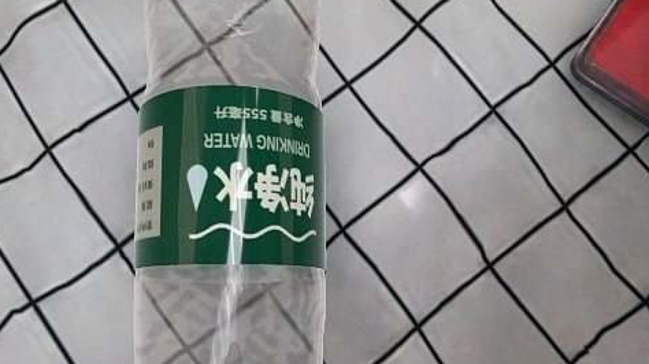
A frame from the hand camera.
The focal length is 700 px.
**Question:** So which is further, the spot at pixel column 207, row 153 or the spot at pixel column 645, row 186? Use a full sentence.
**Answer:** Out of the spot at pixel column 207, row 153 and the spot at pixel column 645, row 186, the one further from the camera is the spot at pixel column 645, row 186.

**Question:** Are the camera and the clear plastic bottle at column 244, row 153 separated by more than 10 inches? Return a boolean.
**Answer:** false

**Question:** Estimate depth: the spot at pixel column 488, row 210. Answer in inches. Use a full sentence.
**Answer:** From where the picture was taken, the spot at pixel column 488, row 210 is about 10.5 inches away.

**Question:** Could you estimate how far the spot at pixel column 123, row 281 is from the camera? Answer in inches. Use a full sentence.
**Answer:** The depth of the spot at pixel column 123, row 281 is 10.3 inches.

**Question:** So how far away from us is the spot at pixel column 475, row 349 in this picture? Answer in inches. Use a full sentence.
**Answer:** The spot at pixel column 475, row 349 lies at roughly 10.3 inches from the camera.

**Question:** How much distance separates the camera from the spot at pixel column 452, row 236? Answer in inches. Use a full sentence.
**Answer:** The distance between the camera and the spot at pixel column 452, row 236 comes out to 10.4 inches.

